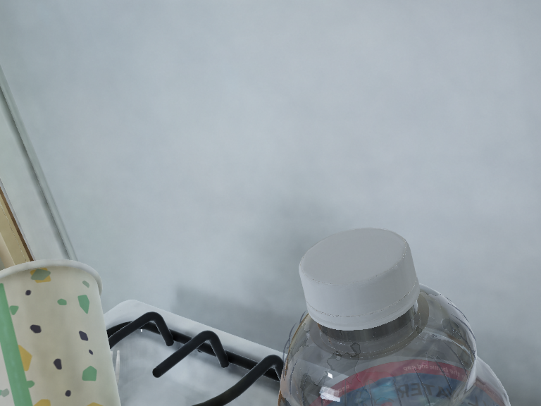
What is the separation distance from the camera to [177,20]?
44.8cm

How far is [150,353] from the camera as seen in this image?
0.529 metres

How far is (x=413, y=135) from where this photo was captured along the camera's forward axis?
375 mm

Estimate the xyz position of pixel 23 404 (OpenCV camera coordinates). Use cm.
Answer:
(-12.4, 10.1, 35.5)

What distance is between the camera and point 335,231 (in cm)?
44.6

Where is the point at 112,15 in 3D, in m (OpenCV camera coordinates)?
(-0.109, -0.128, 0.487)

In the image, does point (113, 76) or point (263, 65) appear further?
point (113, 76)

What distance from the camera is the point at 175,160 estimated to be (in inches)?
20.44

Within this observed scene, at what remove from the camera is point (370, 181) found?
40.9cm

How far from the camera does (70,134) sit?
59.6 cm

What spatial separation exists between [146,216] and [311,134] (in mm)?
210

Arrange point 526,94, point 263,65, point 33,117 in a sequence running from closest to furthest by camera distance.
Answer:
point 526,94 → point 263,65 → point 33,117

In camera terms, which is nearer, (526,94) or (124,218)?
(526,94)

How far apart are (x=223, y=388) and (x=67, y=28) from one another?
0.936ft

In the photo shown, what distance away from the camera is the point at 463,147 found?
0.359 meters

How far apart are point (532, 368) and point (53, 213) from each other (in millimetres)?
471

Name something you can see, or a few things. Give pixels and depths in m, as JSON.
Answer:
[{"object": "patterned paper cup", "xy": [53, 305], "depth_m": 0.380}, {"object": "stove grate", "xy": [163, 329], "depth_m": 0.502}]

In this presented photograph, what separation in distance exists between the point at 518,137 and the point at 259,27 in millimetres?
157
